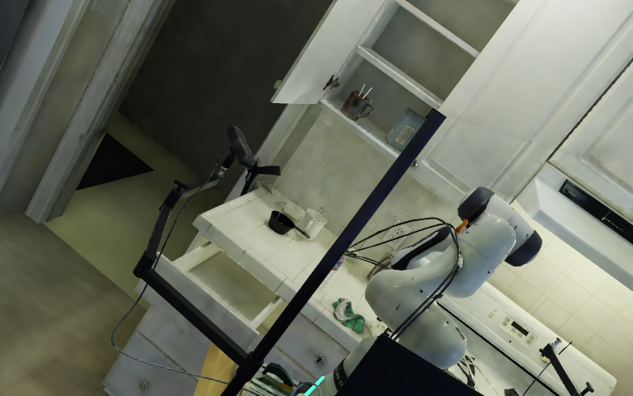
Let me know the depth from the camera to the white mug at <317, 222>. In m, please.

2.09

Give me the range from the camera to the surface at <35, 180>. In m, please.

2.73

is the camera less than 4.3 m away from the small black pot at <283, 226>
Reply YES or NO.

YES

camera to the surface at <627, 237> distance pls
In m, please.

1.75

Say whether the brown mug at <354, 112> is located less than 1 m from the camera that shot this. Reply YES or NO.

NO

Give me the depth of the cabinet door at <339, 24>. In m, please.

1.66

